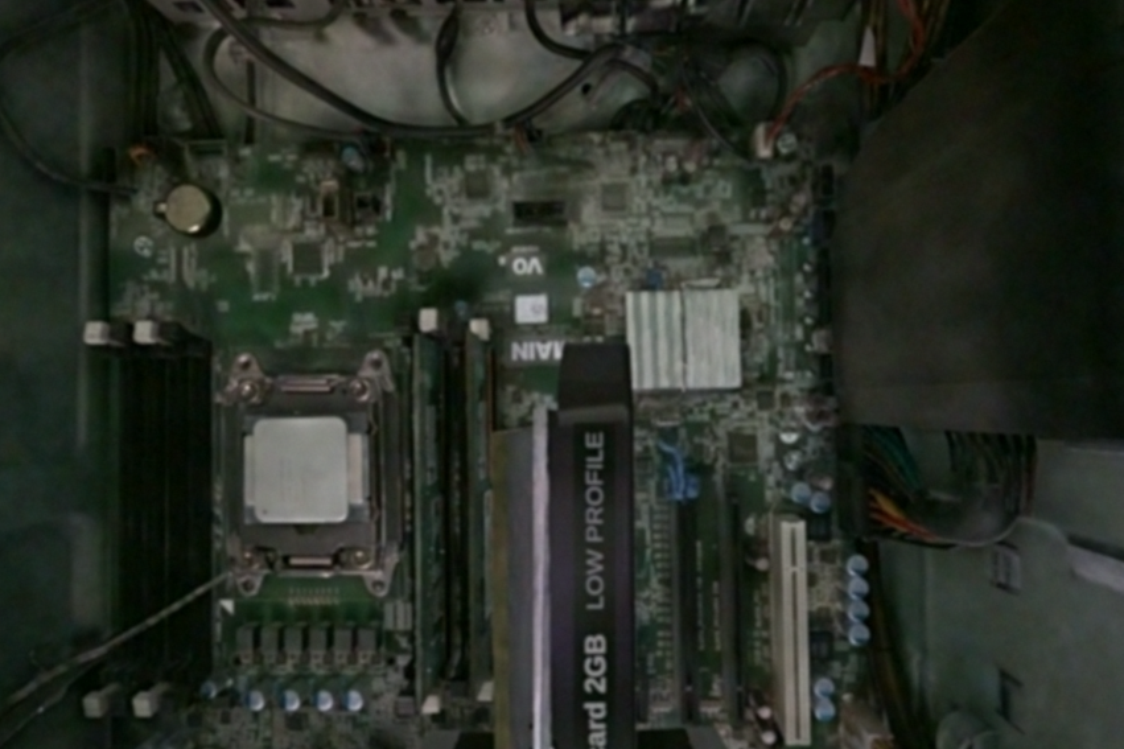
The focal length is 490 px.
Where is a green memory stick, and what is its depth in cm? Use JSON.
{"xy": [428, 510], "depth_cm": 18.5}
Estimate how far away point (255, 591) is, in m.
0.209
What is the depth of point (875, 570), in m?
0.199
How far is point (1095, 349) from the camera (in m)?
0.090
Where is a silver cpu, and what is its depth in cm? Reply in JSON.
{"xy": [284, 472], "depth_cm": 20.0}
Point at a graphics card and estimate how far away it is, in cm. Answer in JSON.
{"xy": [559, 554], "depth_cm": 5.6}
